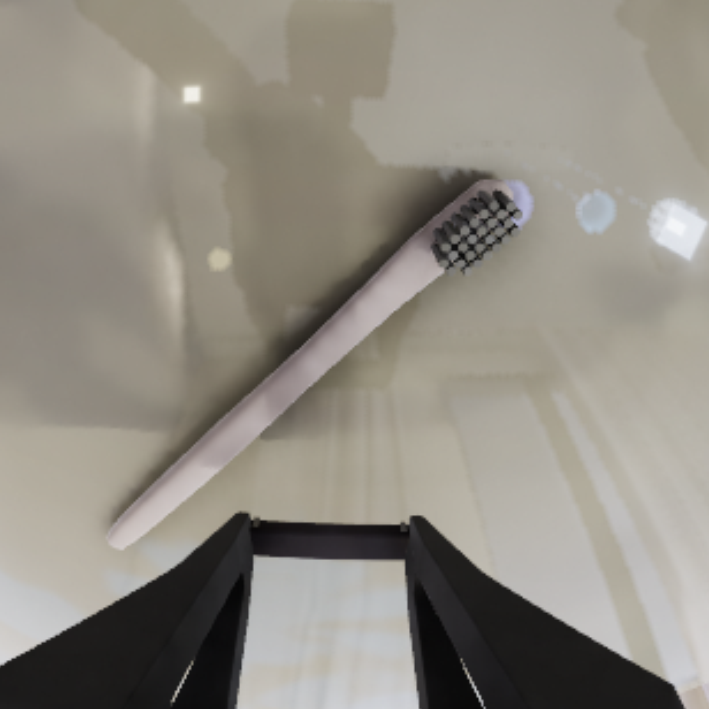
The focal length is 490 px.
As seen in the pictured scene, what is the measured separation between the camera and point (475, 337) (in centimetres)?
12.2

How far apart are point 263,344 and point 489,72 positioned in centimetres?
8.2

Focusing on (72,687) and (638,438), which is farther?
(638,438)

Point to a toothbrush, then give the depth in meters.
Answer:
(429, 256), 0.103 meters

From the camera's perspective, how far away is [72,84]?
0.08 m

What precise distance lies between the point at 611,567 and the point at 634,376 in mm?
119

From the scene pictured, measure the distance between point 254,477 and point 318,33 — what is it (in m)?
0.12

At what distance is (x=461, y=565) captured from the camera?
0.08 meters

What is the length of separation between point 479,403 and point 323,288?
0.06 meters

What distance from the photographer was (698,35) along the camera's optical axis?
0.08 metres

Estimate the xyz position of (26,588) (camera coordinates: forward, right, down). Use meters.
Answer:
(0.199, -0.176, 0.123)

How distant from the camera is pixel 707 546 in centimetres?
19.5

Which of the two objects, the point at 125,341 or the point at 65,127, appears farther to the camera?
the point at 125,341

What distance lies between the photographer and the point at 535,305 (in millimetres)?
117

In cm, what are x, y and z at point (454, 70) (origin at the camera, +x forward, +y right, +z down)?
(8.6, 2.0, -5.8)

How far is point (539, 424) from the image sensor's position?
0.457 ft

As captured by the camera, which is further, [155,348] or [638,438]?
[638,438]

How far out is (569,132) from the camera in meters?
0.09
